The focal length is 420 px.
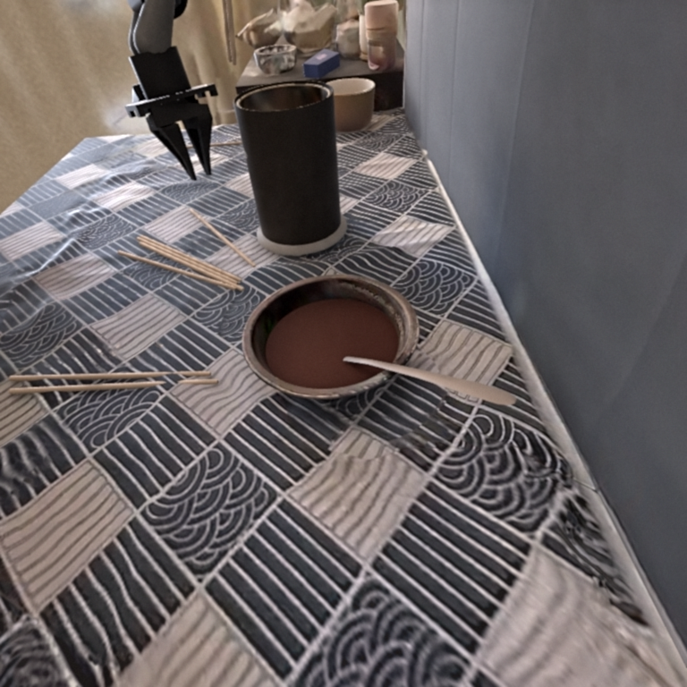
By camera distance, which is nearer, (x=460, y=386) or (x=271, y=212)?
(x=460, y=386)

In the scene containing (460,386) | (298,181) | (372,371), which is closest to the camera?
(460,386)

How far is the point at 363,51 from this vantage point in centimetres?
90.6

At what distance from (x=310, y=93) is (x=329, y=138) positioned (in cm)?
7.5

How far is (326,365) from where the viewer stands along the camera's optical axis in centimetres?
36.2

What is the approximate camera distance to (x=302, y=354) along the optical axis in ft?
1.226

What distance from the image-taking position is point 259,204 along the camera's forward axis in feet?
1.658

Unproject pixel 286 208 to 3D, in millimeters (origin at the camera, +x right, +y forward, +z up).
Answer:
(-66, 489, 157)

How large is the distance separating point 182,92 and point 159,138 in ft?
0.243

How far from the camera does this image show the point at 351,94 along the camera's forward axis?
750 millimetres

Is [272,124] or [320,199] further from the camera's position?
[320,199]

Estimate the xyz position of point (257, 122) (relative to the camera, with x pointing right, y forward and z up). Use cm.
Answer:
(-8.8, 42.7, 22.4)

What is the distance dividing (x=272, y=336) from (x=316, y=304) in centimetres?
5.8

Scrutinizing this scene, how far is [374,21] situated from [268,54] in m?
0.226

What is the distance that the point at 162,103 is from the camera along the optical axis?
49.4 centimetres

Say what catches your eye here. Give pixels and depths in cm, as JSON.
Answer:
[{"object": "round grey bowl", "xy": [274, 56], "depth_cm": 87.0}, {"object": "beige chopstick", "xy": [190, 274], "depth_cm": 50.8}, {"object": "black cylindrical container", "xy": [313, 216], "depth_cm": 50.1}, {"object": "pink cylindrical container", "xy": [378, 24], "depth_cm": 79.9}, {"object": "steel bowl", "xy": [348, 315], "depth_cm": 40.6}]

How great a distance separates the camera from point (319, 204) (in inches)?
19.48

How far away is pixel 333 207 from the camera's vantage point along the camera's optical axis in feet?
1.687
